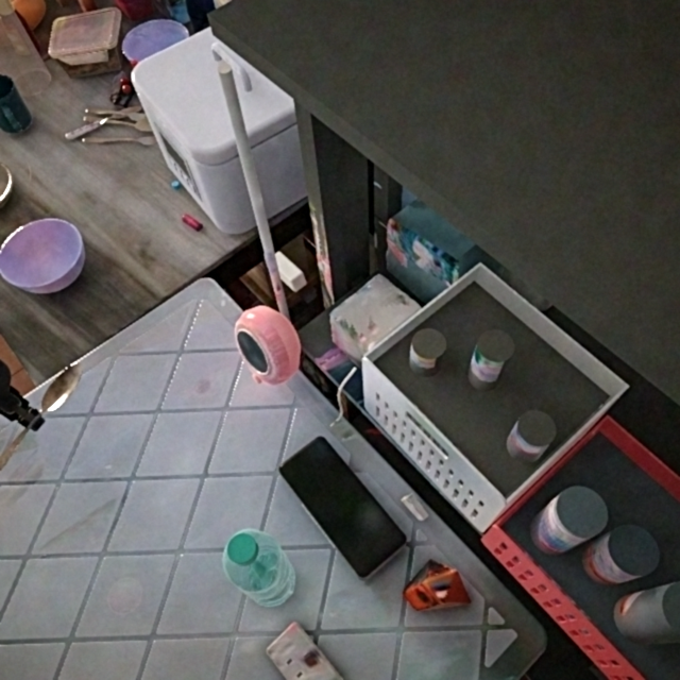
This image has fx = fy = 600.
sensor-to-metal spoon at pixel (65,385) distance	0.915 m
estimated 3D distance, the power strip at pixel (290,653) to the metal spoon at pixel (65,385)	0.505 m
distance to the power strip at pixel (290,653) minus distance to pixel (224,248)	-0.367 m
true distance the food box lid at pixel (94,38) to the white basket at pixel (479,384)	1.187 m
